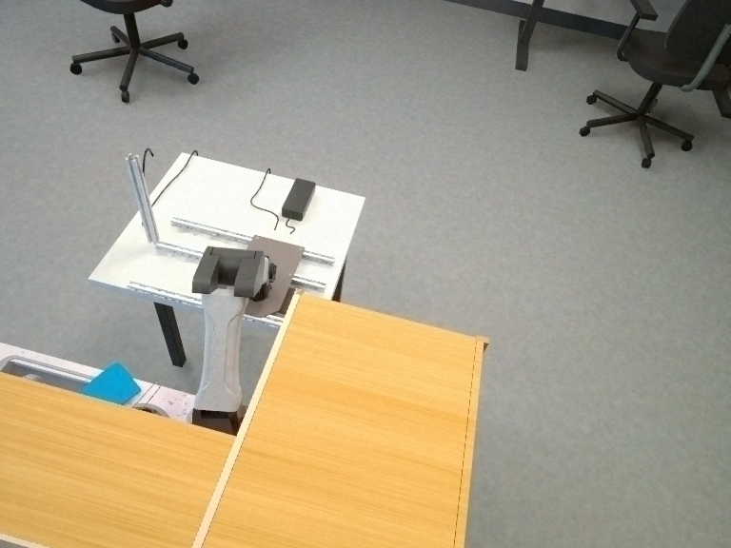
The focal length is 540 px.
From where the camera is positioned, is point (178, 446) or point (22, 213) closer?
point (178, 446)

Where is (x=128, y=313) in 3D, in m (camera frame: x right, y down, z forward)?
(-0.851, 0.141, 1.929)

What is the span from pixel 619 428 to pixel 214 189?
1.557 m

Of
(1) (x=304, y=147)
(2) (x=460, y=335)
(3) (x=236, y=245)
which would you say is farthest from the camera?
(1) (x=304, y=147)

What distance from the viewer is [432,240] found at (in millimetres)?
2347

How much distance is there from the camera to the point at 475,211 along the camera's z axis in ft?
8.198

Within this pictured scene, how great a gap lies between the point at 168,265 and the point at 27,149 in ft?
5.347

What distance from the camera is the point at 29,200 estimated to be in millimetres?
2214

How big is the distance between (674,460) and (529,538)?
616 millimetres

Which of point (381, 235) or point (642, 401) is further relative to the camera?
point (381, 235)

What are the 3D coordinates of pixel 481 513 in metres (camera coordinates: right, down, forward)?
(0.351, 0.726, 1.634)

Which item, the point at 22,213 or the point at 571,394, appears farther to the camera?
the point at 22,213

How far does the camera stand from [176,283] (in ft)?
4.068

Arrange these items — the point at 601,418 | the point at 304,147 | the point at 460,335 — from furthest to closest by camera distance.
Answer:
1. the point at 304,147
2. the point at 601,418
3. the point at 460,335

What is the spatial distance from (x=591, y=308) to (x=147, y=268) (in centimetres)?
172.9

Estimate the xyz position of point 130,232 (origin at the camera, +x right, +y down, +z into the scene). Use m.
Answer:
(-0.575, -0.102, 1.321)

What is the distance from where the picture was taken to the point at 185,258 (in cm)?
129.1

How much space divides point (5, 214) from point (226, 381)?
73.13 inches

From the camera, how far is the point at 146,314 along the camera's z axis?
1936mm

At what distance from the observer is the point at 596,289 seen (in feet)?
7.473

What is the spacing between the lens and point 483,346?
0.743m

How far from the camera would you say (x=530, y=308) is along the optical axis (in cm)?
216.8

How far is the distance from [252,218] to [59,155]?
1516 mm
